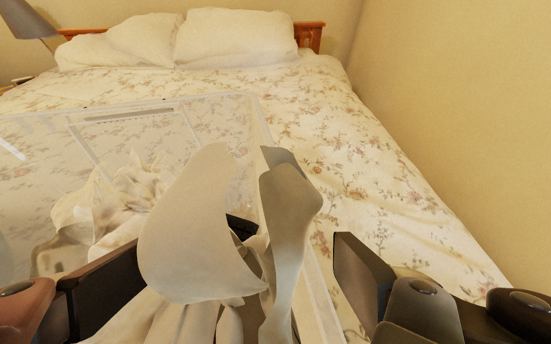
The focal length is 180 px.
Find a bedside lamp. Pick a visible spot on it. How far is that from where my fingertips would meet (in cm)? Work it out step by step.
Where the fingertips would meet: pixel (251, 242), depth ≈ 10.1 cm
Bedside lamp: pixel (25, 13), depth ≈ 100.5 cm
Forward = object depth - fingertip depth = 100.5 - 10.1 = 90.4 cm
Right of the fingertips ≈ -140.6 cm
Down from the fingertips ≈ -93.9 cm
Distance = sqrt(forward^2 + right^2 + down^2) = sqrt(90.4^2 + (-140.6)^2 + (-93.9)^2) = 191.7 cm
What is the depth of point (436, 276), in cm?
28.1
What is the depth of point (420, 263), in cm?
29.3
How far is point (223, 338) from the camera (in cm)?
13.7
